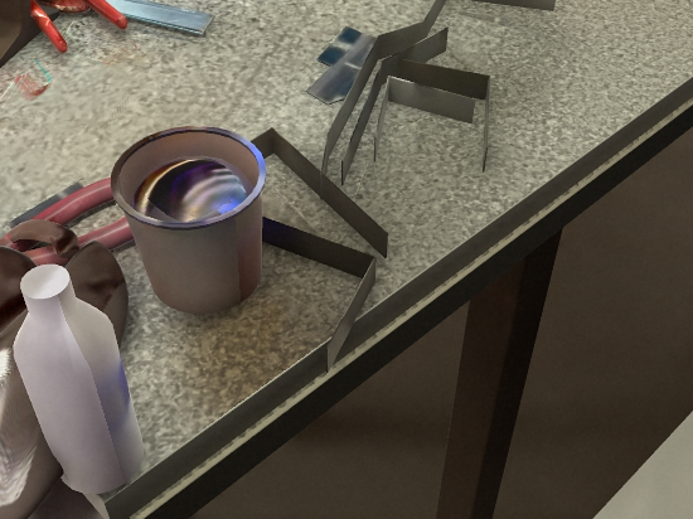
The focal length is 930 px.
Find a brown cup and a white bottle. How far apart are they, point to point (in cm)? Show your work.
Brown cup: at (231, 263), depth ≈ 54.2 cm
White bottle: at (74, 376), depth ≈ 41.0 cm
Offset in the image plane ≈ 6.1 cm
Depth offset = 54.2 − 41.0 = 13.2 cm
Straight-line distance = √(offset in the image plane² + depth offset²) = √(6.1² + 13.2²) = 14.5 cm
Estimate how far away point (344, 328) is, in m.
0.549
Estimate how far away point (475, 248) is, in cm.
64.1
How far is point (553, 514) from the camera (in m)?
1.521
